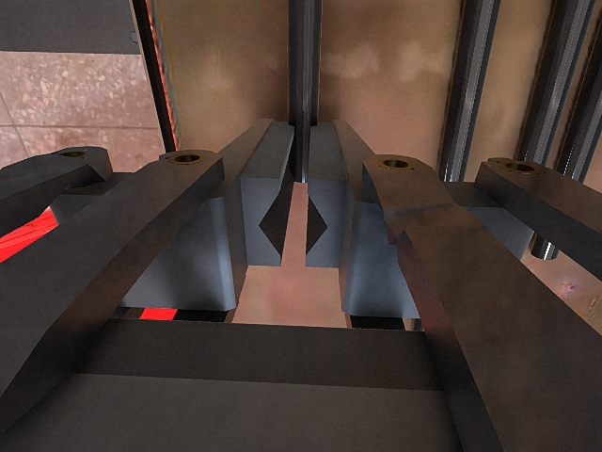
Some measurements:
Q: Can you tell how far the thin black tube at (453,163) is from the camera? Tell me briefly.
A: In camera coordinates, the thin black tube at (453,163) has a depth of 0.117 m.
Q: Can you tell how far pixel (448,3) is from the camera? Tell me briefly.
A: In camera coordinates, pixel (448,3) has a depth of 0.099 m.
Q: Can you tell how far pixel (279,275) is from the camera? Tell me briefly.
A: In camera coordinates, pixel (279,275) has a depth of 0.158 m.
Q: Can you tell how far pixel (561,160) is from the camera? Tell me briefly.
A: In camera coordinates, pixel (561,160) has a depth of 0.119 m.
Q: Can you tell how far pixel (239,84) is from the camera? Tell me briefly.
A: In camera coordinates, pixel (239,84) has a depth of 0.113 m.
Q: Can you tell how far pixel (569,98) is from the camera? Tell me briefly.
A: In camera coordinates, pixel (569,98) has a depth of 0.111 m.
